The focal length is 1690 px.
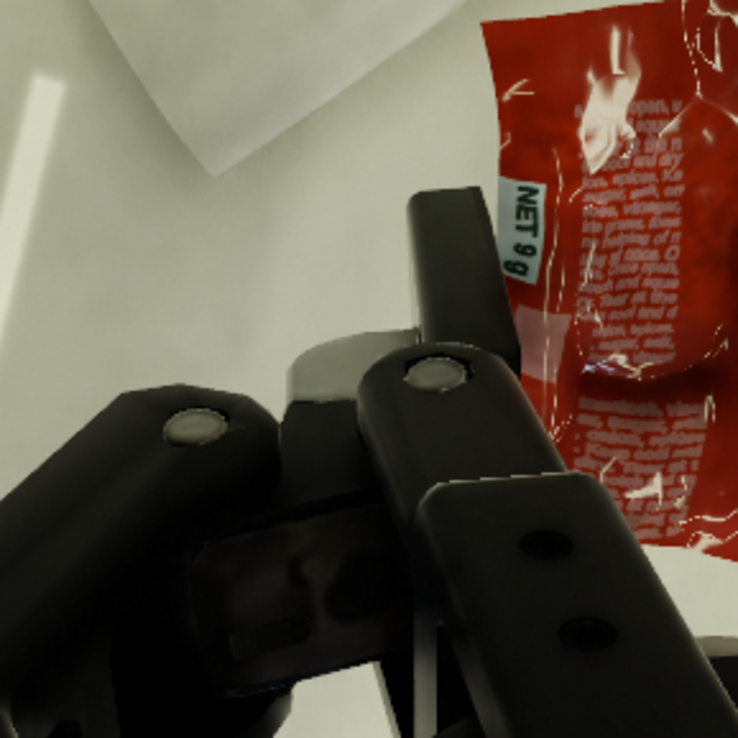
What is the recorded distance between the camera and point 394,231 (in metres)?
0.249

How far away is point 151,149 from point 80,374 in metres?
0.039

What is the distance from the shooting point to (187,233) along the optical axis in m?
0.248

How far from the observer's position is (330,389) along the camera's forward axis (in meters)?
0.137

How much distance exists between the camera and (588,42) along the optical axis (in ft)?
0.503

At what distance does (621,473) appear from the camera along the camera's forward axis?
171 mm

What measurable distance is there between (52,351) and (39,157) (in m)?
0.031

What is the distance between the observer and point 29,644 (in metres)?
0.100

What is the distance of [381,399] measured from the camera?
0.124 metres

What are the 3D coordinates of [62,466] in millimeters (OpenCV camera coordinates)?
(-21, 7, 117)

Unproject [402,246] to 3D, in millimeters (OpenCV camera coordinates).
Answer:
(5, -18, 250)

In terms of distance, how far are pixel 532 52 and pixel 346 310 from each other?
0.106 m

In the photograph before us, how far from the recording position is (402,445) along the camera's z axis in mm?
117

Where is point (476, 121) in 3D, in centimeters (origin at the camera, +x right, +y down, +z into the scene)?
(1.5, -3.5, 24.1)

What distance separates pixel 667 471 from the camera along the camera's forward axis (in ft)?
0.561
